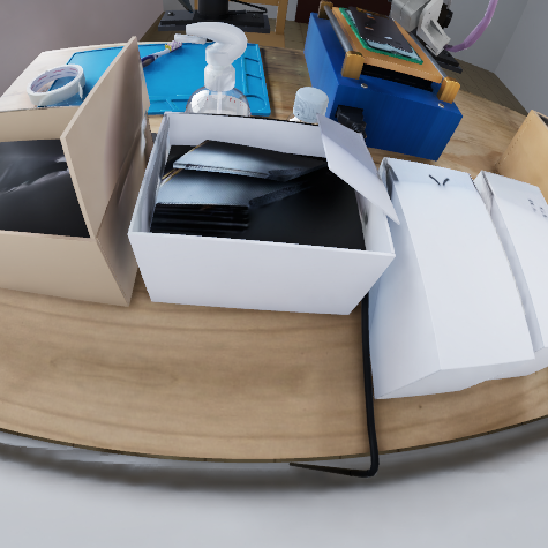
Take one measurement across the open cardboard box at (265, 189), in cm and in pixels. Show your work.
Real size ≈ 16.1 cm
Edge pixels: (259, 308), (270, 118)
Size in pixels = √((270 − 259)² + (308 − 118)²) = 190 px
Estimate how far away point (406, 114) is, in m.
0.347
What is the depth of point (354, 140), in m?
0.255
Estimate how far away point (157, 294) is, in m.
0.284
